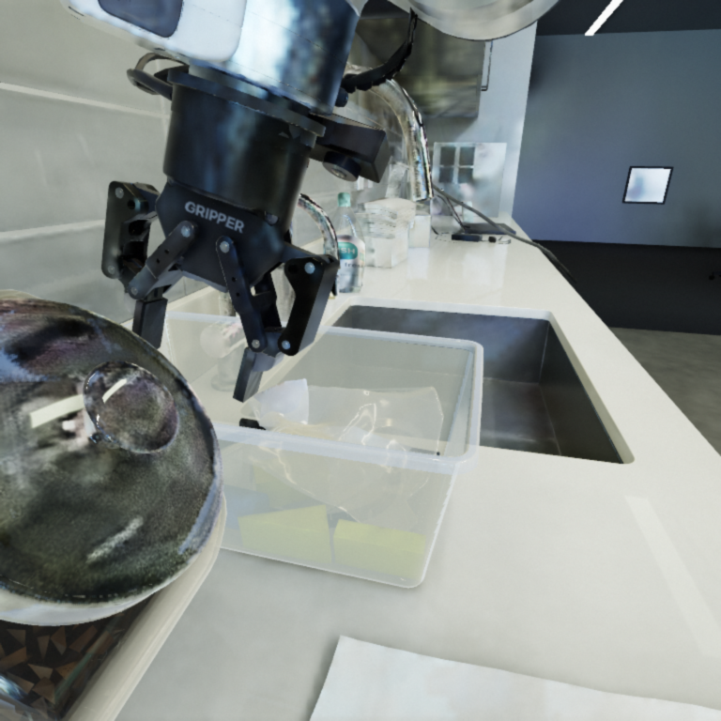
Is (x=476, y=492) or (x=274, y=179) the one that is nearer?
(x=274, y=179)

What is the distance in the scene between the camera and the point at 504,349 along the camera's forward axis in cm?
99.4

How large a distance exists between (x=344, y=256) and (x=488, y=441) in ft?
1.615

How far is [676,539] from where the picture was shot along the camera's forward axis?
13.91 inches

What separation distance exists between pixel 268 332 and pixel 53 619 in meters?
0.169

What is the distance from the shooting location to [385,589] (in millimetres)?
307

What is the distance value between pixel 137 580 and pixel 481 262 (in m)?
1.397

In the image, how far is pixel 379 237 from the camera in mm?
1294

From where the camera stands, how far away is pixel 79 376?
18.5 centimetres

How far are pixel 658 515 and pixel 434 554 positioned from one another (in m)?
0.192

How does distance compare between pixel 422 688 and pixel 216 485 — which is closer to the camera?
pixel 216 485

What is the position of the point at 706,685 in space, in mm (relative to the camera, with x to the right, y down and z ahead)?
(186, 175, 252)

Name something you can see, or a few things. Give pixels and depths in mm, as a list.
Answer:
- large faucet spout (401,103): 592 mm
- small faucet spout (329,235): 568 mm

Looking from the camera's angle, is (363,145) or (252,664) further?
(363,145)

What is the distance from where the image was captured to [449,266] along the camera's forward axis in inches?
53.80

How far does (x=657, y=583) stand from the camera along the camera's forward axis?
315 mm

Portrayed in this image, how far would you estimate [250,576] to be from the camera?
12.37 inches

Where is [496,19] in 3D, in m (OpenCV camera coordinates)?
(0.059, -0.149, 0.205)
